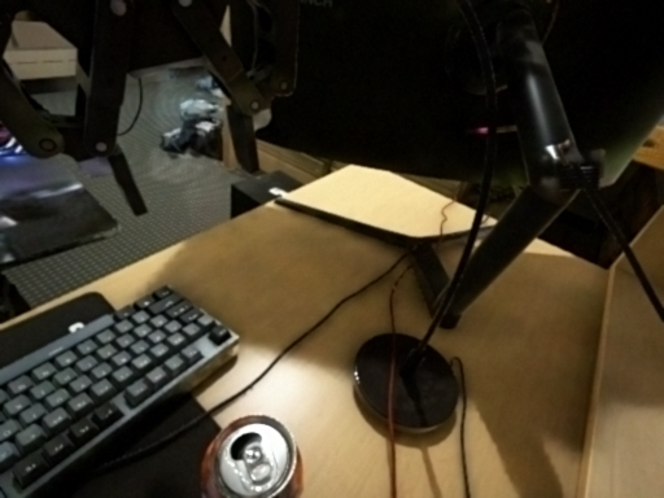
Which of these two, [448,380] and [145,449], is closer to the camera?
[145,449]

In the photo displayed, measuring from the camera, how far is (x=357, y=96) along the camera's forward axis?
532mm

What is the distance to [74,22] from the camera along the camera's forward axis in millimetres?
138

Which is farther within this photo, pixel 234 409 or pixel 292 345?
pixel 292 345

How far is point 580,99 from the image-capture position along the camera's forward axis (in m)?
0.518

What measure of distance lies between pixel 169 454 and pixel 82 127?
29.6 cm

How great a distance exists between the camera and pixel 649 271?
2.227 ft

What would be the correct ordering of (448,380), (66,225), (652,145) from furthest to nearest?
(652,145) → (66,225) → (448,380)

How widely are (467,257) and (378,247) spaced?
33.4cm

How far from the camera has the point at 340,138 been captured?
58.6 cm

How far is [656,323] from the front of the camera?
587mm

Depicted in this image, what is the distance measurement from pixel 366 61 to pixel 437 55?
93mm

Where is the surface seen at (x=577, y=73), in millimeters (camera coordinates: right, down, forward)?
(327, -234, 491)

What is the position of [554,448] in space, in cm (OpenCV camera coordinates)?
(24.4, 21.8, 40.4)

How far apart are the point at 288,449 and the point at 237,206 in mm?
1205

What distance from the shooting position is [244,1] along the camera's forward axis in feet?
1.653

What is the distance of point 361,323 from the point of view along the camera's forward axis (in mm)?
501
